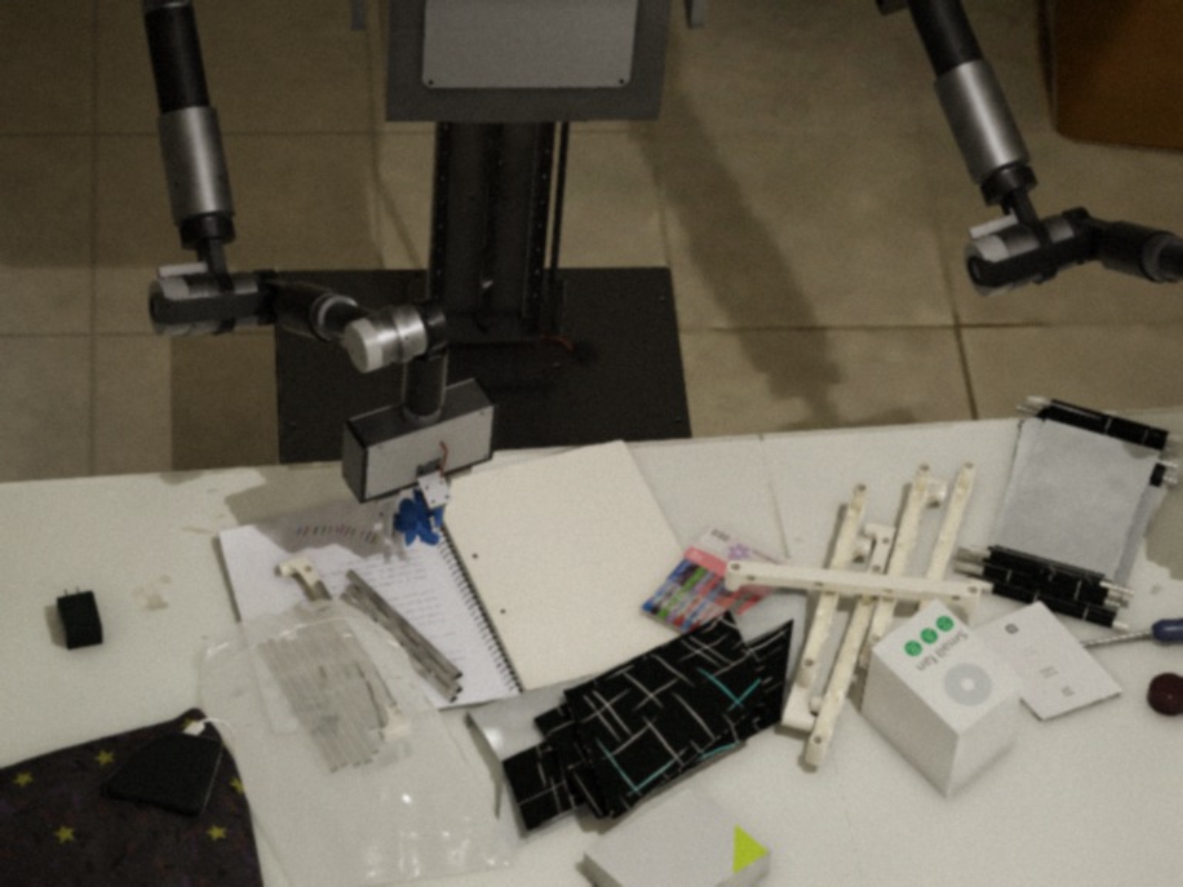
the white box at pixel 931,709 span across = 17 cm
